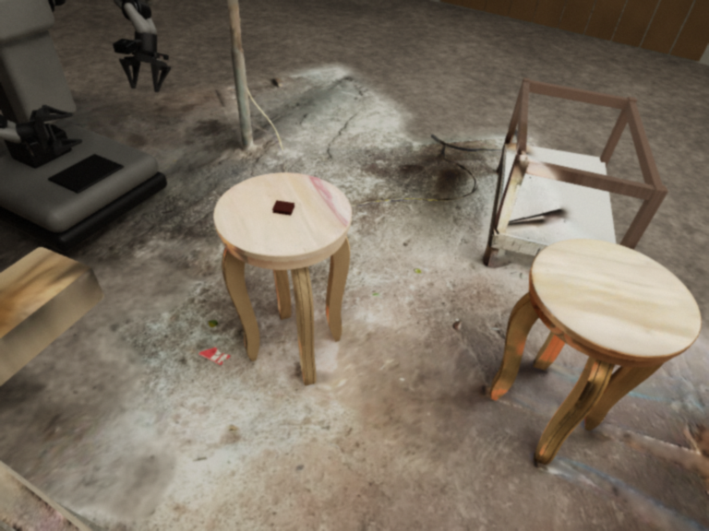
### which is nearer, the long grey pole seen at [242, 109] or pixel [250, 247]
pixel [250, 247]

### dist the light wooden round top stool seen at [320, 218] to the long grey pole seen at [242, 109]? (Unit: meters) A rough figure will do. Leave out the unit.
1.2

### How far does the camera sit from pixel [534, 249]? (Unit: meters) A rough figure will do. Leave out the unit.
1.7

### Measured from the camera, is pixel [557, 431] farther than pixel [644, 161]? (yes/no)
no

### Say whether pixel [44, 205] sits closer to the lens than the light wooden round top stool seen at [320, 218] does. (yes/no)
no

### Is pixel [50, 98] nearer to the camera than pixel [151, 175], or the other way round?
pixel [50, 98]

